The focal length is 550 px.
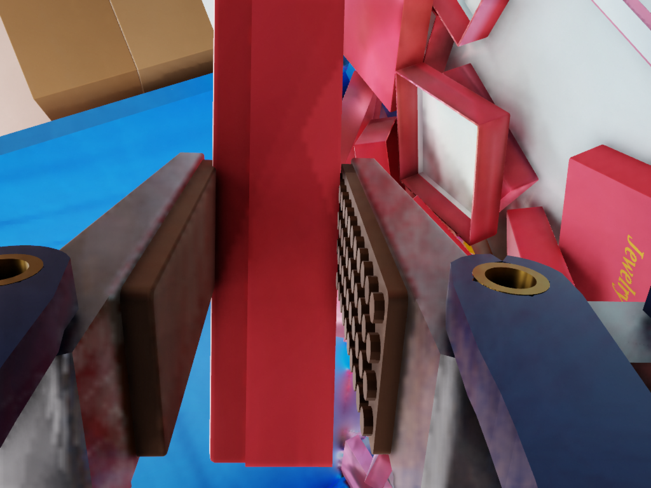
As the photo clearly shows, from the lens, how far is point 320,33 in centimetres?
9.3

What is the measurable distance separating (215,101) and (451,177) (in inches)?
12.31

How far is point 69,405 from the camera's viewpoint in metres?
0.041

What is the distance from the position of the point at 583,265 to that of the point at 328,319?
24.2 cm

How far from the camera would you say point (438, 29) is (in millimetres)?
346

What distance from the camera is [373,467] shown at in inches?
24.86

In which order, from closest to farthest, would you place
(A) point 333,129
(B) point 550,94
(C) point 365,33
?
(A) point 333,129
(B) point 550,94
(C) point 365,33

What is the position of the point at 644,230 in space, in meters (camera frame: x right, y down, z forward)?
(0.145, -0.006, 0.248)

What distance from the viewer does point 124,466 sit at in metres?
0.053

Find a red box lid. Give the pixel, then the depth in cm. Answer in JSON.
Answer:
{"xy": [452, 117], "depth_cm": 35.6}

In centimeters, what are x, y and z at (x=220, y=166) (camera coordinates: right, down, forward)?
(-1.8, -1.3, 9.4)

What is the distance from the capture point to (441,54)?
1.213 ft

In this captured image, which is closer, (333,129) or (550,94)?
(333,129)

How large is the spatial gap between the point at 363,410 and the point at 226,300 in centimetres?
4.2

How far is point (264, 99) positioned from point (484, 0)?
0.804ft

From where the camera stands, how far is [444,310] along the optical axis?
0.048 metres

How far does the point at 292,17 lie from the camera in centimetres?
9.2

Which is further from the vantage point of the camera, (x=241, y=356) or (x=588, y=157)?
(x=588, y=157)
